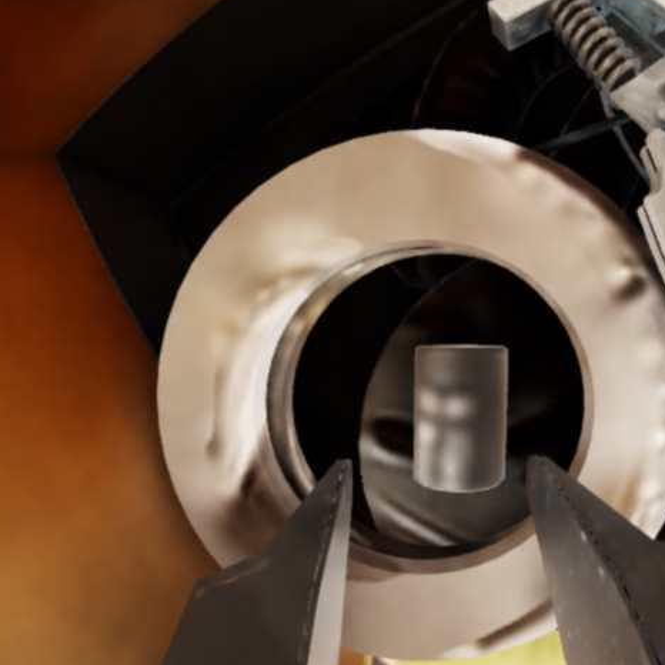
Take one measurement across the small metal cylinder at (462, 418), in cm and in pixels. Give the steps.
True size ≈ 1.6 cm
Endpoints: (414, 418), (506, 418)
Apparent size = 506 − 414 = 92 px
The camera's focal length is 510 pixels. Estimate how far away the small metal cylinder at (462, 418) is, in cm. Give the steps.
Depth = focal length × true size ÷ apparent size = 510 × 1.6 ÷ 92 = 8.9 cm
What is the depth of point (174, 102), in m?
0.114
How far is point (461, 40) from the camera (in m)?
0.121
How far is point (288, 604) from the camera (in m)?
0.038
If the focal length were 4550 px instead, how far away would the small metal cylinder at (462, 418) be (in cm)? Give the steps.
Depth = focal length × true size ÷ apparent size = 4550 × 1.6 ÷ 92 = 79.1 cm
